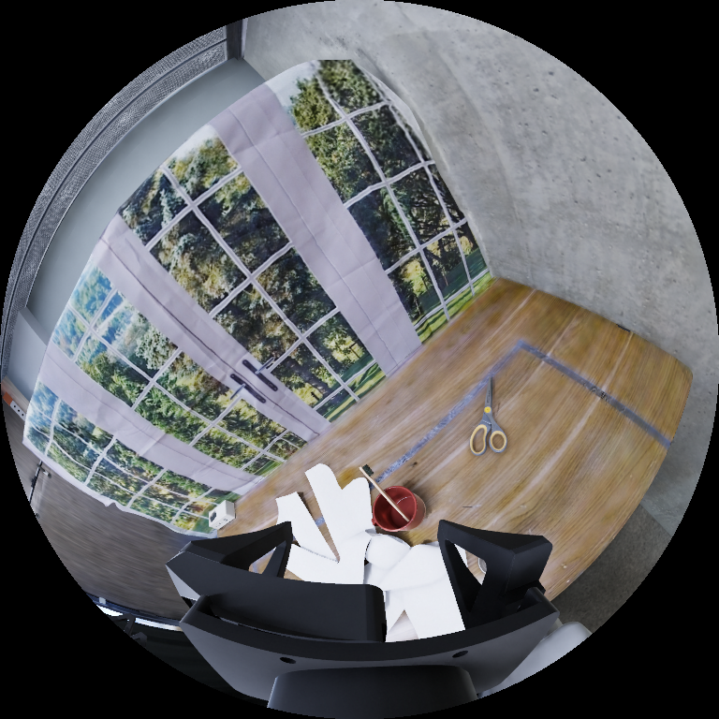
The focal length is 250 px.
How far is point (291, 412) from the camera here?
683mm

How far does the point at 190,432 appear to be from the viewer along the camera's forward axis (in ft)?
1.78

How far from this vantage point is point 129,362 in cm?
38.3

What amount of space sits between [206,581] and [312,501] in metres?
0.67

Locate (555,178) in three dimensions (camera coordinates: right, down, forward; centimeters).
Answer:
(42.5, -39.2, 31.2)

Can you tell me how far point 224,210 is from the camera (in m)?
0.37

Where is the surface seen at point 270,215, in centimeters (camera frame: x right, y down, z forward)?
(-18.2, -29.2, 42.4)

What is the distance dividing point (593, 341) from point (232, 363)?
89.0 cm

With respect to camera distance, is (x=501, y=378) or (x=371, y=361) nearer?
(x=501, y=378)

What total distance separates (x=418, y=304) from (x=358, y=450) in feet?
1.49

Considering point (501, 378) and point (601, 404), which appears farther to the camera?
point (501, 378)

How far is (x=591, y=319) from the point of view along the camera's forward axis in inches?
17.91

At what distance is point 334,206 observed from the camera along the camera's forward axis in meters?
0.49

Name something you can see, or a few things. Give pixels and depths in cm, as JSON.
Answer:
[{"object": "white box", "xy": [224, 513], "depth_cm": 70.1}, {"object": "grey scissors", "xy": [489, 422], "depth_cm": 49.2}]

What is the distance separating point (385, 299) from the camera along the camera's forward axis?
649mm

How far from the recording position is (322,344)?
0.64 metres

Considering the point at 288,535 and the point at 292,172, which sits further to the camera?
the point at 292,172

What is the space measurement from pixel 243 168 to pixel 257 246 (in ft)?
0.57
